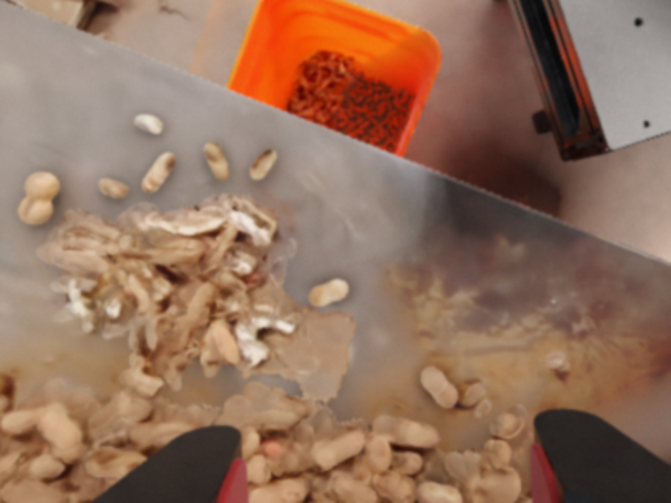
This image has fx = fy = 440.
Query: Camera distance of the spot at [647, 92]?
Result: Roughly 0.553 m
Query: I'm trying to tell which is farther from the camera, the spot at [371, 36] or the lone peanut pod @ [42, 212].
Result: The spot at [371, 36]
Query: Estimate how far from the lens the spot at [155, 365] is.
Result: Roughly 0.311 m
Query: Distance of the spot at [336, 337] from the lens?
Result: Roughly 0.297 m
